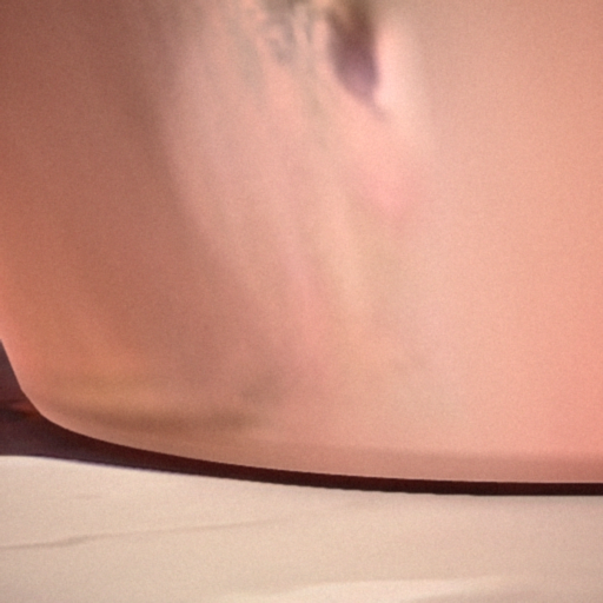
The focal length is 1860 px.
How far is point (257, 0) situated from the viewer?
1.200 ft

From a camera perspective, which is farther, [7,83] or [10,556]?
[7,83]

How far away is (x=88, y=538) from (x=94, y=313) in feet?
0.24

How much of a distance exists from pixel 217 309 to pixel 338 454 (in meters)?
0.04

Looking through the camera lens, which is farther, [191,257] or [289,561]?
[191,257]

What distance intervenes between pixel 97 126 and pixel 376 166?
68mm

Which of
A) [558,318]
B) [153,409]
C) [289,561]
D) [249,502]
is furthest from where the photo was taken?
[153,409]

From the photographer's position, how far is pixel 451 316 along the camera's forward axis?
37.9 centimetres

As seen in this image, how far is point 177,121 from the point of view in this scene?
387 mm

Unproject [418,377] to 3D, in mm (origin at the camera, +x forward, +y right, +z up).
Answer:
(387, 24, -16)

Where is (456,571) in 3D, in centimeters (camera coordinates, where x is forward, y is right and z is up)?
(33.8, 2.8, -4.9)

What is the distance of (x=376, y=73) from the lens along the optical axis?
1.189ft

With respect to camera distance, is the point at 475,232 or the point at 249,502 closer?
the point at 475,232

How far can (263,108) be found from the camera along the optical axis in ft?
1.23

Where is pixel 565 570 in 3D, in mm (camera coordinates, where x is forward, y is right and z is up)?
(335, 48, -48)

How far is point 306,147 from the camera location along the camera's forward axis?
37.5 cm

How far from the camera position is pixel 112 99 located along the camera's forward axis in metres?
0.40

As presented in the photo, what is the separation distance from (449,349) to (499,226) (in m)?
0.03

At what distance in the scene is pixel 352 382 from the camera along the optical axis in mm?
393

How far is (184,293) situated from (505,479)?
0.264 ft

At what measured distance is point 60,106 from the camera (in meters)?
0.41

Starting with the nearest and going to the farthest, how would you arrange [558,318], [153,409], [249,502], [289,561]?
[289,561]
[558,318]
[249,502]
[153,409]

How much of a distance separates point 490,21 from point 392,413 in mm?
88
